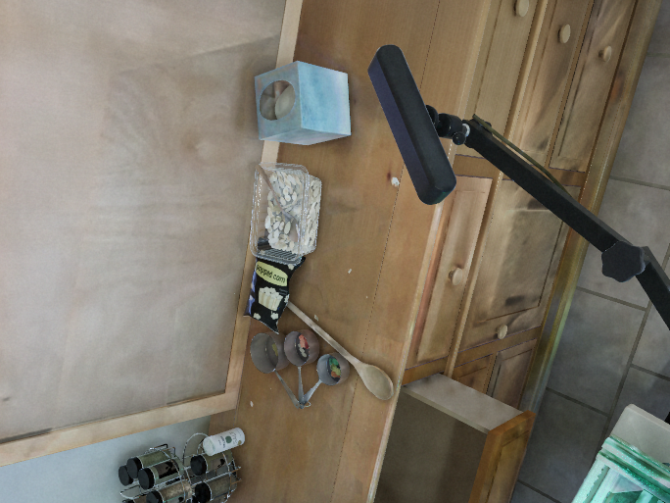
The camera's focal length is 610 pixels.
[request] Edge to edge, how wide is the blue tissue box at (295,88), in m? Roughly is fine. Leave out the unit.
[reply] 0.17
[request] What's the straight distance from the small measuring cup at (342,361) over to the blue tissue box at (295,88), in m? Roughly is fine. Leave out the unit.
[reply] 0.50
[request] Tell me the distance between the camera and the blue tissue box at (295,88). I need it in m. Roughly is fine. Leave out the unit.
[reply] 1.04
